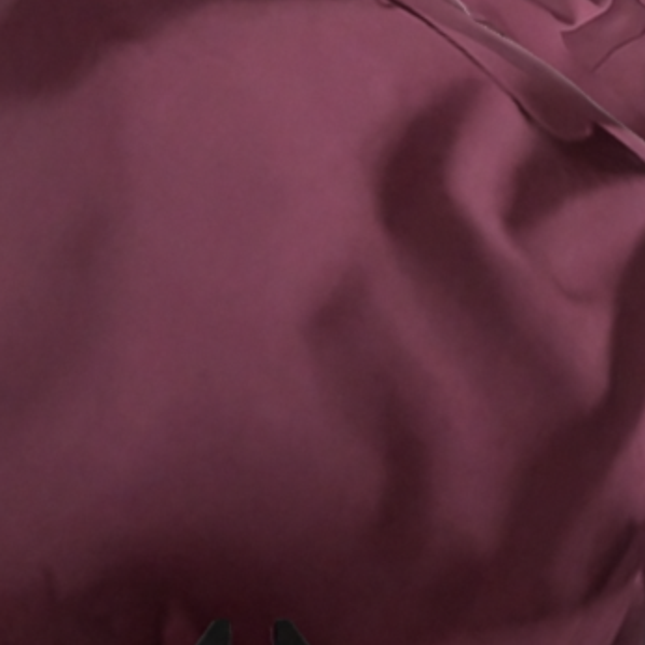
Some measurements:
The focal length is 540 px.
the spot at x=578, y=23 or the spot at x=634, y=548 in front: spot at x=634, y=548
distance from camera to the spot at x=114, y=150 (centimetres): 13.9
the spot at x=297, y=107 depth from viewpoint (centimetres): 14.9
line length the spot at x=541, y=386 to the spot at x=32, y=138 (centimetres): 15.6
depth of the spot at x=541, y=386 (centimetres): 13.1
